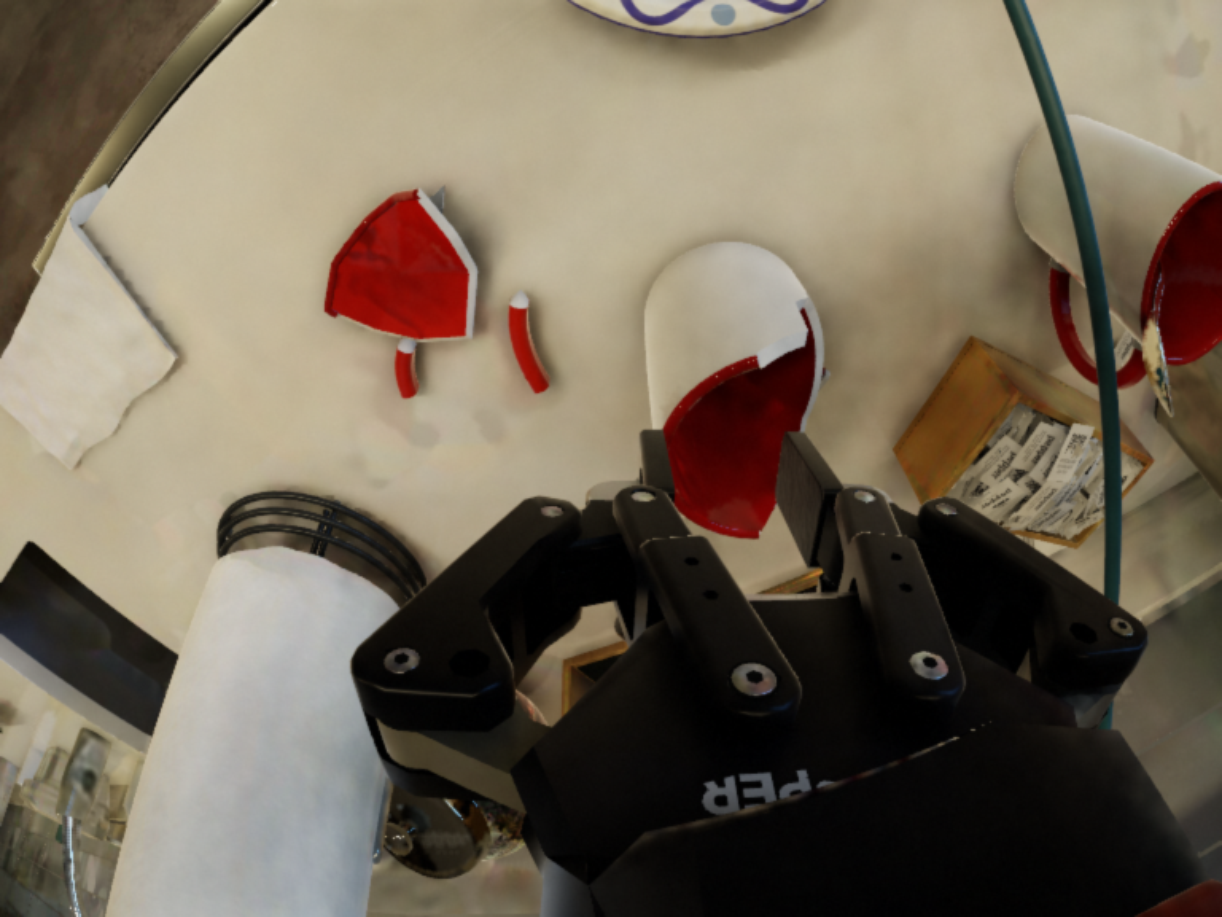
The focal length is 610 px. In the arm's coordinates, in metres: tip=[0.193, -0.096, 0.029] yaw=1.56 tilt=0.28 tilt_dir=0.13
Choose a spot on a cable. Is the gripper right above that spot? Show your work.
Cable: at (1065, 153)
Going straight down, the gripper lands at: (702, 392)
Error right in the image ~ 0.126 m
Error up in the image ~ 0.095 m
Image right, in the arm's axes = (cos(yaw), sin(yaw)) = (cos(1.56), sin(1.56)) = (0.011, 1.000)
Image up, in the arm's axes = (-sin(yaw), cos(yaw)) = (-1.000, 0.011)
Move = error right * image right + error up * image up = 0.126 * (0.011, 1.000) + 0.095 * (-1.000, 0.011) = (-0.094, 0.127) m
Goal = tip + move = (0.193, -0.096) + (-0.094, 0.127) = (0.099, 0.031) m
Length of the move = sqrt((-0.094)**2 + 0.127**2) = 0.158 m
Lined up (within 0.02 m)? 0.158 >= 0.02, so no
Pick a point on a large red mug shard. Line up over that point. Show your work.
Large red mug shard: at (374, 271)
Going straight down, the gripper lands at: (702, 392)
Error right in the image ~ -0.140 m
Error up in the image ~ 0.002 m
Image right, in the arm's axes = (cos(yaw), sin(yaw)) = (cos(1.56), sin(1.56)) = (0.011, 1.000)
Image up, in the arm's axes = (-sin(yaw), cos(yaw)) = (-1.000, 0.011)
Move = error right * image right + error up * image up = -0.140 * (0.011, 1.000) + 0.002 * (-1.000, 0.011) = (-0.004, -0.140) m
Goal = tip + move = (0.193, -0.096) + (-0.004, -0.140) = (0.189, -0.236) m
Length of the move = sqrt((-0.004)**2 + (-0.140)**2) = 0.140 m
Already lined up (within 0.02 m)? 0.140 >= 0.02, so no
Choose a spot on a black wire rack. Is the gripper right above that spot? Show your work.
Black wire rack: at (331, 521)
Going straight down, the gripper lands at: (702, 392)
Error right in the image ~ -0.202 m
Error up in the image ~ -0.158 m
Image right, in the arm's axes = (cos(yaw), sin(yaw)) = (cos(1.56), sin(1.56)) = (0.011, 1.000)
Image up, in the arm's axes = (-sin(yaw), cos(yaw)) = (-1.000, 0.011)
Move = error right * image right + error up * image up = -0.202 * (0.011, 1.000) + (-0.158) * (-1.000, 0.011) = (0.156, -0.204) m
Goal = tip + move = (0.193, -0.096) + (0.156, -0.204) = (0.349, -0.300) m
Length of the move = sqrt(0.156**2 + (-0.204)**2) = 0.257 m
Lined up (within 0.02 m)? 0.257 >= 0.02, so no
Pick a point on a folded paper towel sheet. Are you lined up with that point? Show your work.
Folded paper towel sheet: at (70, 341)
Going straight down, the gripper lands at: (702, 392)
Error right in the image ~ -0.367 m
Error up in the image ~ -0.018 m, ignoring height (the point only appears above the landing spot because of the viewpoint)
Image right, in the arm's axes = (cos(yaw), sin(yaw)) = (cos(1.56), sin(1.56)) = (0.011, 1.000)
Image up, in the arm's axes = (-sin(yaw), cos(yaw)) = (-1.000, 0.011)
Move = error right * image right + error up * image up = -0.367 * (0.011, 1.000) + (-0.018) * (-1.000, 0.011) = (0.014, -0.367) m
Goal = tip + move = (0.193, -0.096) + (0.014, -0.367) = (0.207, -0.463) m
Length of the move = sqrt(0.014**2 + (-0.367)**2) = 0.367 m
Lined up (within 0.02 m)? 0.367 >= 0.02, so no
